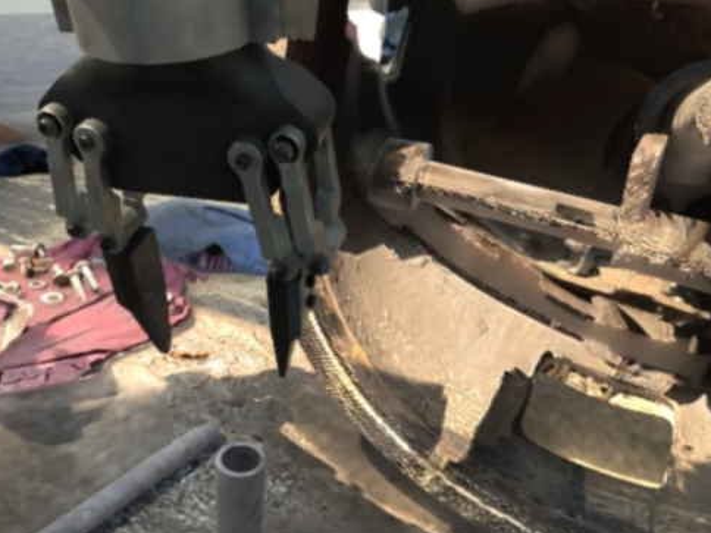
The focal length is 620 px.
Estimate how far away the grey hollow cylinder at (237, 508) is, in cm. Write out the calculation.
True size ~ 2.6 cm
Endpoints: (216, 508), (264, 508)
Size in pixels = 264 - 216 = 48 px
Depth = focal length * true size / size in pixels = 620 * 2.6 / 48 = 33.6 cm
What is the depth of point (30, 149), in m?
0.954
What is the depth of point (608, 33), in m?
0.436
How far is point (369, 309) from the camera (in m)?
0.421
